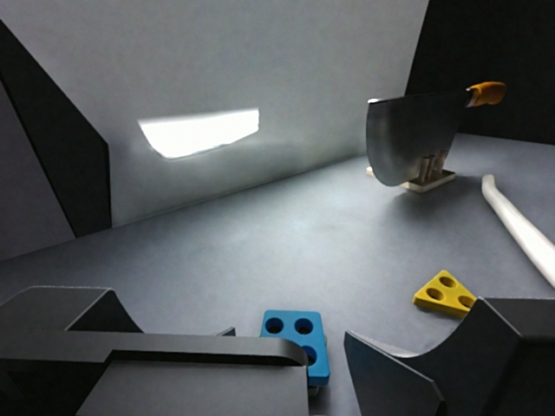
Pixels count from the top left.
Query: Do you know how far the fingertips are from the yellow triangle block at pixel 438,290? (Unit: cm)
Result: approximately 13.3 centimeters
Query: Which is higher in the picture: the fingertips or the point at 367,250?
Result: the point at 367,250
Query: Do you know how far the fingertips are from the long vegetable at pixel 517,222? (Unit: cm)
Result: approximately 28.7 centimeters
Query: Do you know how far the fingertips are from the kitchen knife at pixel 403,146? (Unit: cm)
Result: approximately 29.2 centimeters
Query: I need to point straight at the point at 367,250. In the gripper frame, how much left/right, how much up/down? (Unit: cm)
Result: 8.1 centimeters right / 1.7 centimeters down
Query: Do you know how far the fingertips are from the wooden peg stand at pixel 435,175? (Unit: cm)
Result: approximately 39.9 centimeters
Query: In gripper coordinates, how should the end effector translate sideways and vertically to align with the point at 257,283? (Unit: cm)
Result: 2.8 centimeters left / 2.3 centimeters down
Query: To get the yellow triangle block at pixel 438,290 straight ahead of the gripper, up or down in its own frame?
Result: down
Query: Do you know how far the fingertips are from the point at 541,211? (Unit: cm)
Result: approximately 38.9 centimeters
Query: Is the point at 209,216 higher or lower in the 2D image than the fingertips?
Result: higher
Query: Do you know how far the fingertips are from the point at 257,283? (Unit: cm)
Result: approximately 7.9 centimeters
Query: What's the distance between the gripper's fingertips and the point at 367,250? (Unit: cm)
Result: approximately 14.8 centimeters
